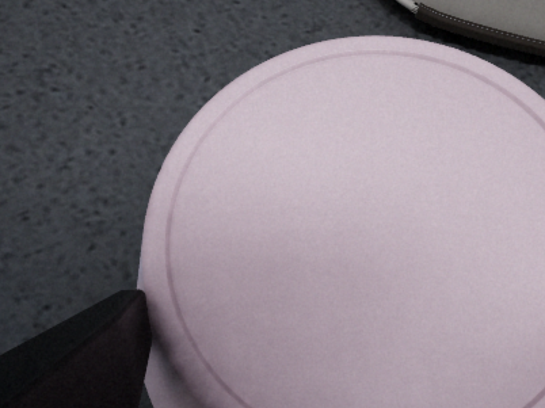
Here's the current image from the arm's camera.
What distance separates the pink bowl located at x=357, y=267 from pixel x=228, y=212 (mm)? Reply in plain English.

Taking depth into account, the pink bowl located at x=357, y=267 and pixel x=228, y=212 are 26 mm apart.

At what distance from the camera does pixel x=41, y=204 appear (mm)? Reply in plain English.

Seen from the camera, pixel x=41, y=204 lies at a depth of 218 mm.

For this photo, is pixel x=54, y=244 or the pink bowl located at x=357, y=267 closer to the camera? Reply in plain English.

Of pixel x=54, y=244 and the pink bowl located at x=357, y=267, the shallower in depth is the pink bowl located at x=357, y=267.

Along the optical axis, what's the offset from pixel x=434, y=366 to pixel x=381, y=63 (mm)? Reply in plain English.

Taking pixel x=434, y=366 as the reference, pixel x=381, y=63 is farther away by 25 mm.

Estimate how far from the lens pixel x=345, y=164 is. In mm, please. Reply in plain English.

The z-distance from the camera to pixel x=345, y=164 is 113 mm.

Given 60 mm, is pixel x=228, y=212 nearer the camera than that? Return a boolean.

False

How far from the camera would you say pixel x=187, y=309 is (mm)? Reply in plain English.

In this image, the depth of pixel x=187, y=309 is roughly 105 mm.

